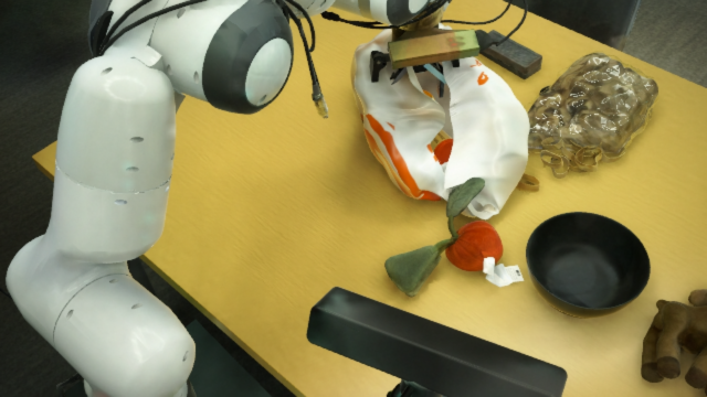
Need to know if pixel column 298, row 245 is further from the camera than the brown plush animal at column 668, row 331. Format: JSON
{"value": true}
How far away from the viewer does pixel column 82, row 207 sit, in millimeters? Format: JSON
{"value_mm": 710}
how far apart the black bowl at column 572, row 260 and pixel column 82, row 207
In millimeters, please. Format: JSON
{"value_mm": 733}
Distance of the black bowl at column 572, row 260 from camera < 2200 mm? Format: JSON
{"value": true}
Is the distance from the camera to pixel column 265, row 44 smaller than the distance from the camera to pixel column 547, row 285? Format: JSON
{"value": true}
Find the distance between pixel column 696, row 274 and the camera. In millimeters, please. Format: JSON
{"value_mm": 1118}
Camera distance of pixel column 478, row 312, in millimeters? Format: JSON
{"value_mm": 1101}
